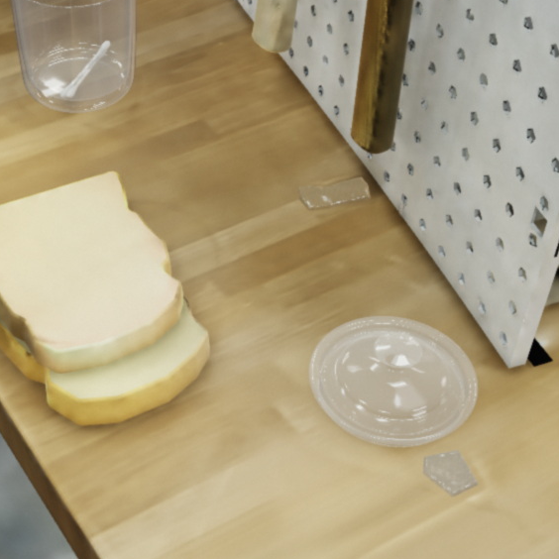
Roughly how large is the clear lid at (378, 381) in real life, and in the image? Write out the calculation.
Actual size ≈ 9.3 cm
Edges: (309, 381), (477, 381)
Size in the image = 477 - 309 = 168 px
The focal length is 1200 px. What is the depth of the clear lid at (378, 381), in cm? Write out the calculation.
Depth = focal length * actual size / size in the image = 1200 * 9.3 / 168 = 66.4 cm
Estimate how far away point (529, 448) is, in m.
0.65
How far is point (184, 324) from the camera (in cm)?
69.2
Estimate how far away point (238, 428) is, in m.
0.67
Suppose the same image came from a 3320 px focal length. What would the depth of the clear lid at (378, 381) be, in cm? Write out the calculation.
Depth = focal length * actual size / size in the image = 3320 * 9.3 / 168 = 183.8 cm
